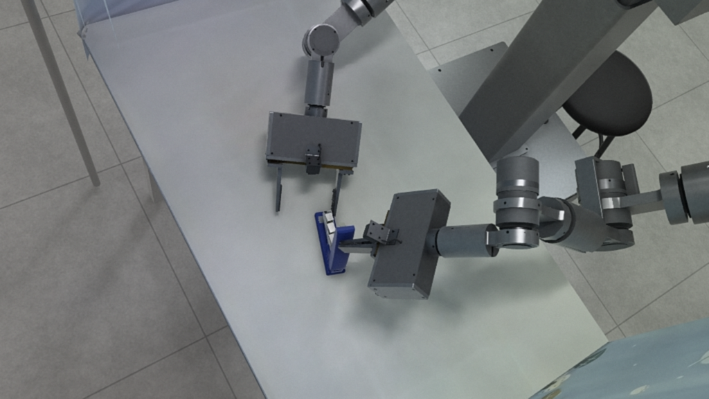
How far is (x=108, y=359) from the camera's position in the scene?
1.638m

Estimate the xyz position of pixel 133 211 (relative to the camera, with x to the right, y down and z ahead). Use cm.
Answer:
(-66.2, 3.6, 181.6)

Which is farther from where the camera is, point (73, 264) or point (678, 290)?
point (678, 290)

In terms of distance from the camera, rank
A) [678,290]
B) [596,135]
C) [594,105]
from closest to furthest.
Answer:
[594,105]
[678,290]
[596,135]

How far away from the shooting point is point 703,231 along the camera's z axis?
2267 millimetres

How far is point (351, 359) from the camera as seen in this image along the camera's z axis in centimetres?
104.2

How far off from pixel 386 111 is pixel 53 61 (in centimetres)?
70.5

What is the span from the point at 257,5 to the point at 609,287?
1518 millimetres

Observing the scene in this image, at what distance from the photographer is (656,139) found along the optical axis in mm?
2399

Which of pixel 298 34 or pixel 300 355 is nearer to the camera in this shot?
pixel 300 355

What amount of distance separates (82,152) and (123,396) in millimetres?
661

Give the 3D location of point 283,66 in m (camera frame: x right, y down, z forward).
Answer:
(-0.147, -0.274, 1.251)

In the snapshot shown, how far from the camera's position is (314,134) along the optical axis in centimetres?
107.1

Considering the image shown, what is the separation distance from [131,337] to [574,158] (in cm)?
134.7

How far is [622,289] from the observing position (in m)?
2.087

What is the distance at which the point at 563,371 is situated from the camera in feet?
3.675

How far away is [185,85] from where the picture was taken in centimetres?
118.3
